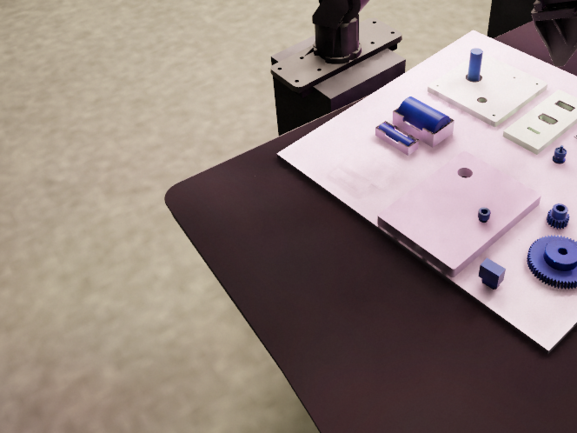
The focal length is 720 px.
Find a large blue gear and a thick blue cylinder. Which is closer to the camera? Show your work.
Large blue gear: at (570, 259), depth ≈ 70.7 cm
Thick blue cylinder: at (412, 113), depth ≈ 88.7 cm
Depths: 70.7 < 88.7
Closer to the camera: large blue gear
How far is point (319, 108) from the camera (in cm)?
101.8
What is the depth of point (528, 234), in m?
0.762
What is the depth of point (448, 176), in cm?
81.9
